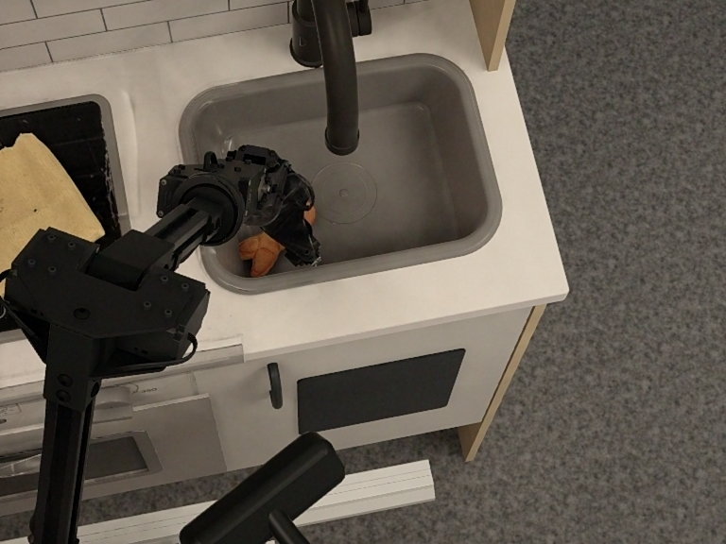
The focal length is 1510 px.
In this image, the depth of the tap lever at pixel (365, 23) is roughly 1.21 metres.
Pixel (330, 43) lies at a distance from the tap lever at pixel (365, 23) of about 0.16 metres.
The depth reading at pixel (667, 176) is 1.93 metres.
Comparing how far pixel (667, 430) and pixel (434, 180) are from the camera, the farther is pixel (667, 430).
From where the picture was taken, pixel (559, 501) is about 1.79 metres away.
